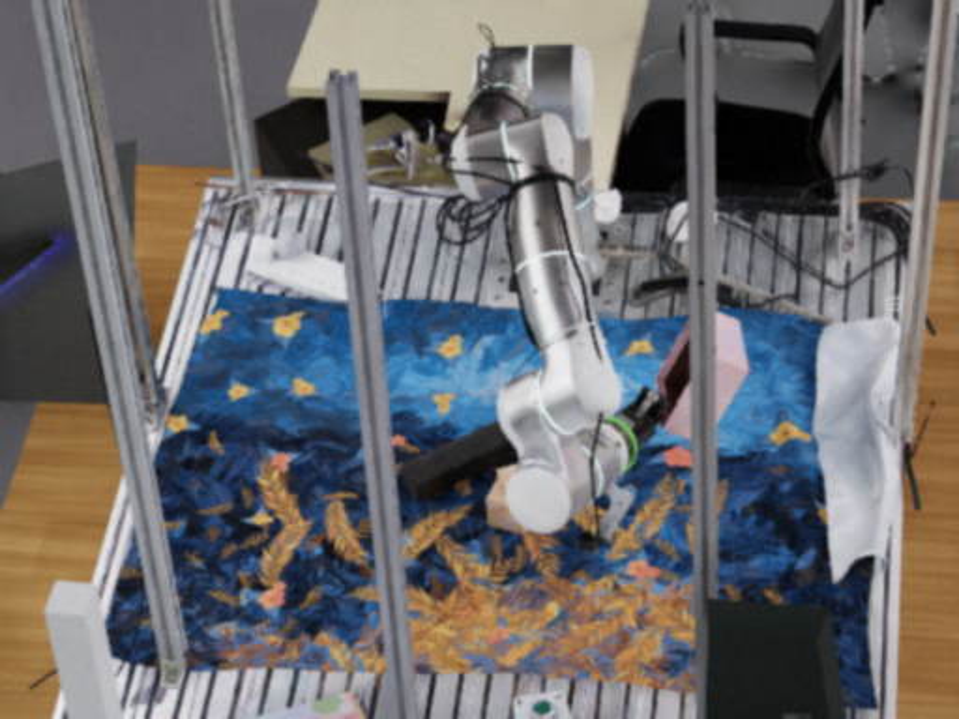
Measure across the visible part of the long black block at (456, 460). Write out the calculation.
Physical size ≈ 6.0 cm
Opposite edges: (449, 444), (465, 479)
Size in the image = sqrt((465 - 449)^2 + (479 - 444)^2) = 38 px
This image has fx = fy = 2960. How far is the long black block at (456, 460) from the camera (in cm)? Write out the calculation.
Distance = focal length * physical size / size in the image = 2960 * 6.0 / 38 = 467.4 cm
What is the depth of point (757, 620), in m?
3.853
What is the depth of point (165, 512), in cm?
454.2
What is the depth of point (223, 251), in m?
5.000
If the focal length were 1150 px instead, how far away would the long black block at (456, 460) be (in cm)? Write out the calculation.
Distance = focal length * physical size / size in the image = 1150 * 6.0 / 38 = 181.6 cm
